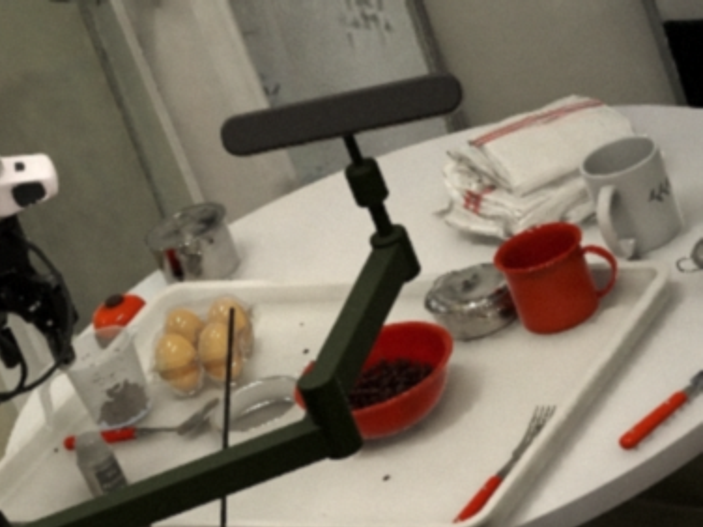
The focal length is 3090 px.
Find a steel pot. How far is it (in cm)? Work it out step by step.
Pixel: (225, 260)
Edge pixels: (162, 277), (235, 245)
Apparent size = √((235 − 162)² + (277 − 245)²) = 80 px
Real size ≈ 8.9 cm
Distance from the camera = focal length × real size ÷ apparent size = 3090 × 8.9 ÷ 80 = 343.8 cm
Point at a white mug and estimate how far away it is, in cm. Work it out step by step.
Pixel: (632, 178)
Edge pixels: (613, 140), (650, 251)
Apparent size = √((650 − 613)² + (251 − 140)²) = 117 px
Real size ≈ 12.4 cm
Distance from the camera = focal length × real size ÷ apparent size = 3090 × 12.4 ÷ 117 = 327.5 cm
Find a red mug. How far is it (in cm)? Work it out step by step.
Pixel: (556, 294)
Edge pixels: (512, 296), (607, 251)
Apparent size = √((607 − 512)² + (296 − 251)²) = 105 px
Real size ≈ 10.3 cm
Distance from the camera = focal length × real size ÷ apparent size = 3090 × 10.3 ÷ 105 = 303.1 cm
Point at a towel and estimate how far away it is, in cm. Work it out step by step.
Pixel: (537, 159)
Edge pixels: (476, 174), (618, 112)
Apparent size = √((618 − 476)² + (174 − 112)²) = 155 px
Real size ≈ 16.7 cm
Distance from the camera = focal length × real size ÷ apparent size = 3090 × 16.7 ÷ 155 = 332.9 cm
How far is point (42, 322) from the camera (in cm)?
298.6
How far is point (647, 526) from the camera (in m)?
4.087
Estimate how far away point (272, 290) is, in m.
3.346
